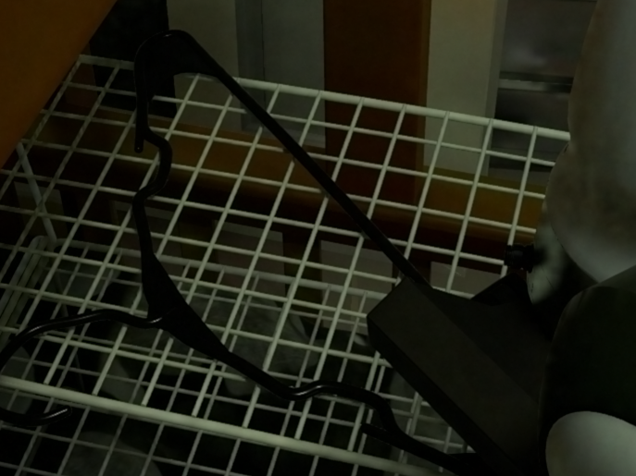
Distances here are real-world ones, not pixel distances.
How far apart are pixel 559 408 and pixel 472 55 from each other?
165.1 cm

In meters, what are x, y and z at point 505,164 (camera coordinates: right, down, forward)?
(0.347, -0.138, 2.434)

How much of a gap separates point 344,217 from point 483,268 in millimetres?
125

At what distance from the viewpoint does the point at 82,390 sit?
3.693 feet

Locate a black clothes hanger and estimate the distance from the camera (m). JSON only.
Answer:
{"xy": [187, 58], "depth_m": 0.838}

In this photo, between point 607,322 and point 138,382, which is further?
point 138,382

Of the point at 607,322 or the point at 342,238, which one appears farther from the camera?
the point at 342,238

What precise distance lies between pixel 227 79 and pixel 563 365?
0.51 meters

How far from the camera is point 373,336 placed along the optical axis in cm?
50.2

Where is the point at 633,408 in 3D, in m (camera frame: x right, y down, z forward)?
(0.074, 0.040, 0.312)

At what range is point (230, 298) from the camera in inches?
44.53

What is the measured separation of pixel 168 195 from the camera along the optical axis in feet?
3.79

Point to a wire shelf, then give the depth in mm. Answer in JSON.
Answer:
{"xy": [26, 258], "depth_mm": 981}

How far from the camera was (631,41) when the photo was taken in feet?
1.24

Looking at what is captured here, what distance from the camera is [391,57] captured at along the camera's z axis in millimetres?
972

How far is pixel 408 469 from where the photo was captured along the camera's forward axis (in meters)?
0.65

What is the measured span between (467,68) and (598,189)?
1.57 metres

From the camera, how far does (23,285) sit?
95.3 cm
